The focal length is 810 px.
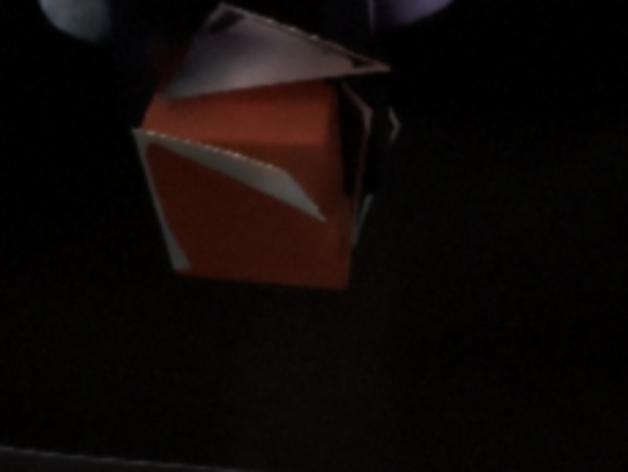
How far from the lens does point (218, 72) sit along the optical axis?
121 mm

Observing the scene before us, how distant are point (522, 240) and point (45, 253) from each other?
0.106 metres

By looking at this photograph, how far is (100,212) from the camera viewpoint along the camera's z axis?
0.638ft

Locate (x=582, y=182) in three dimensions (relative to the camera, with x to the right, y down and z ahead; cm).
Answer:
(5.4, -1.1, 17.5)

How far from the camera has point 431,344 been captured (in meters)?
0.152

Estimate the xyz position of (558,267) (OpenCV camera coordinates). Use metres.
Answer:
(0.044, 0.006, 0.160)

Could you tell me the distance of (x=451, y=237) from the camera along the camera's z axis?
0.170 meters

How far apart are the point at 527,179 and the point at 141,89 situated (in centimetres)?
9.0

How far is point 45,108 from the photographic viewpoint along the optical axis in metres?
0.209

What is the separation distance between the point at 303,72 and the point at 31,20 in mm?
112

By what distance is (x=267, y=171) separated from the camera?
0.110 meters

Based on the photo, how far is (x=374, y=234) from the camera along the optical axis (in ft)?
0.571

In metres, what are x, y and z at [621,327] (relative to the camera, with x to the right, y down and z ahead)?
(0.051, 0.015, 0.149)

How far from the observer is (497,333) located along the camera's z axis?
152 millimetres

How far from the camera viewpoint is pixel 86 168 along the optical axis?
0.684 feet
